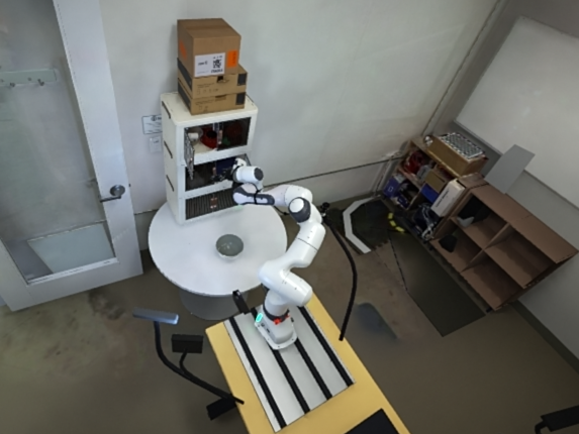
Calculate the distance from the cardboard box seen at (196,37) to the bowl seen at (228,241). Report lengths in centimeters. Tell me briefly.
roughly 123 centimetres

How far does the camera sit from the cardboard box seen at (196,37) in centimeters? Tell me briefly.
Estimated at 144 centimetres.

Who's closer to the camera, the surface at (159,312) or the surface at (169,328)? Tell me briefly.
The surface at (159,312) is closer to the camera.

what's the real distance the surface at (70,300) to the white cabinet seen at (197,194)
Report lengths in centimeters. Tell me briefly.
The distance is about 136 centimetres.

